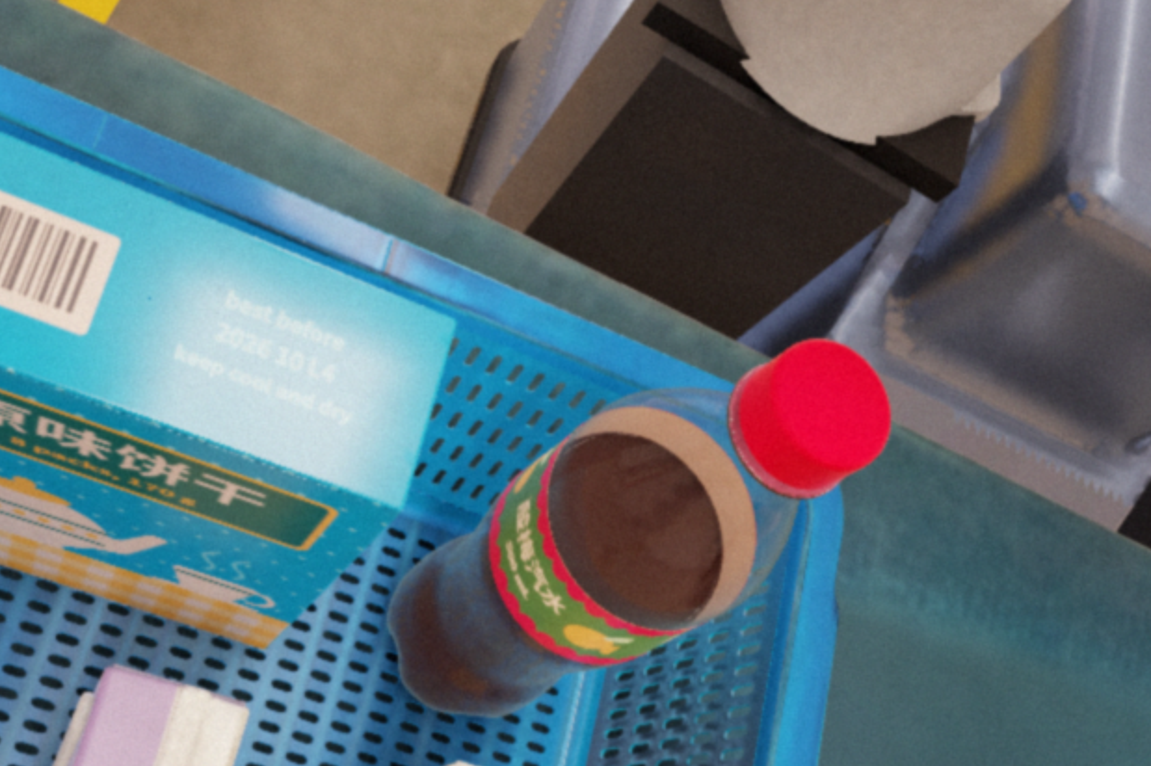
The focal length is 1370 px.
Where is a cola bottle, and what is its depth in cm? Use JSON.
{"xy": [662, 488], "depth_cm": 32.2}
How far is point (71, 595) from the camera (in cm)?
46.2
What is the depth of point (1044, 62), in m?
0.752
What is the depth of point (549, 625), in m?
0.376
